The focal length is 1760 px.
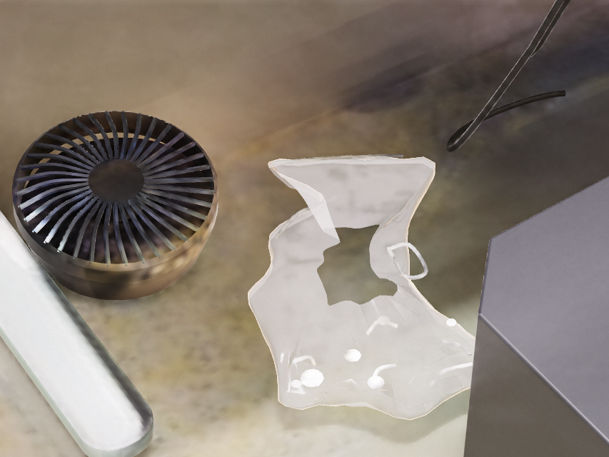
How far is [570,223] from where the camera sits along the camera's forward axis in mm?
1498

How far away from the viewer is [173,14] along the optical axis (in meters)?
2.093

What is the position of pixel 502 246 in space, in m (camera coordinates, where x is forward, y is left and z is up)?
(1.480, -0.166, -0.015)

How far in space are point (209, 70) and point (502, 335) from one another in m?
0.718

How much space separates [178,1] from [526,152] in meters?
0.474

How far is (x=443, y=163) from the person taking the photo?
1.914 meters

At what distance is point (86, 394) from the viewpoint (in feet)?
5.404

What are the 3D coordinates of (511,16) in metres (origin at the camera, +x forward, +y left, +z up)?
(2.089, -0.246, 0.252)

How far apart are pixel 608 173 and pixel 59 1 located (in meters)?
0.690

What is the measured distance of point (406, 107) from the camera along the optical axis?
197.7cm

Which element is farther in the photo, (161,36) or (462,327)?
(161,36)

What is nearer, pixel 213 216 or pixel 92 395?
pixel 92 395

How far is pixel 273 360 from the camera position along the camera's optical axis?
5.646ft

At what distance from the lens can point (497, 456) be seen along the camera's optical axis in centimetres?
150.6

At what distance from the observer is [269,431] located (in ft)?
5.449

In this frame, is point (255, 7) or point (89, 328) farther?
point (255, 7)

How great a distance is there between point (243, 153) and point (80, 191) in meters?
0.235
